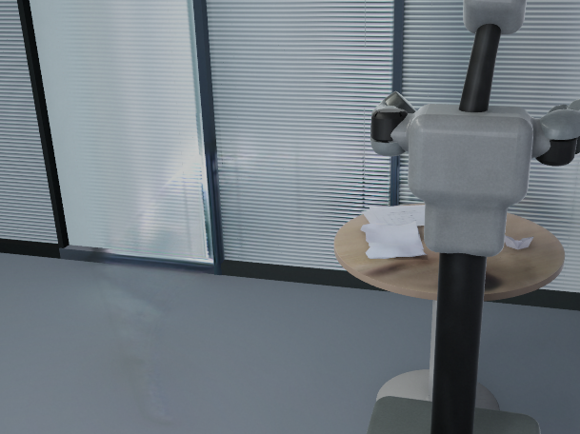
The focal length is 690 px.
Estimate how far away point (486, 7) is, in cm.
165.6
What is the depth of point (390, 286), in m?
2.26
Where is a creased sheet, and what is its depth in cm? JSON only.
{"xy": [388, 238], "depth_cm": 260.6}
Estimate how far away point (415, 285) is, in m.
2.25
